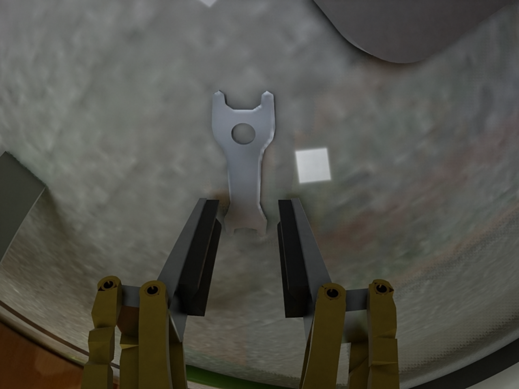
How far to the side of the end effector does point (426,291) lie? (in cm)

20.9 cm right

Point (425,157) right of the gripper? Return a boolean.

True

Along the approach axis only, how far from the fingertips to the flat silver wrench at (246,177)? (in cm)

Roughly 1.1 cm

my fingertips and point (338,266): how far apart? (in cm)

Roughly 11.2 cm

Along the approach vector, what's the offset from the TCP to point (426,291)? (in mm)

Roughly 46 mm

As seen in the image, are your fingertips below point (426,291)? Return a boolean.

False

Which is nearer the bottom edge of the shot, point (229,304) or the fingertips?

Point (229,304)

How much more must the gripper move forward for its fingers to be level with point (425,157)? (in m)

Roughly 0.010 m

